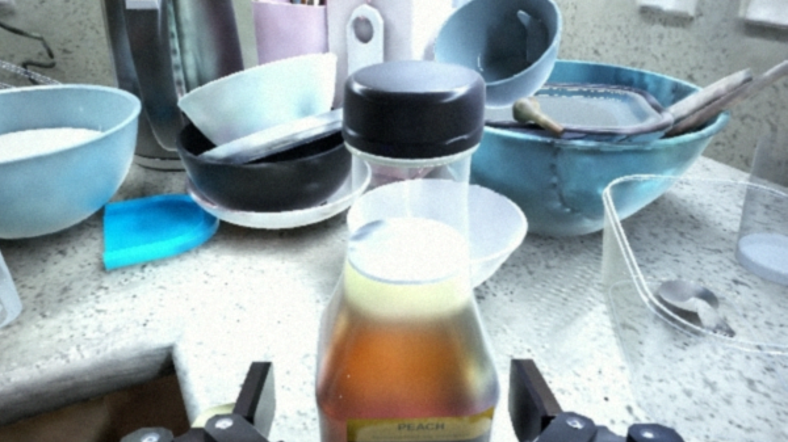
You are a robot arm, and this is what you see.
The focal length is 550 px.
In the camera on the hand, the light blue bowl at [103, 167] is how much up or down from the gripper center line?
=> 0.040 m up
In the camera on the hand, the white utensil at [359, 53] is how much up or down from the gripper center line?
=> 0.137 m up
In the camera on the hand, the spot at [610, 387] is how much up or down from the gripper center line?
=> 0.073 m down
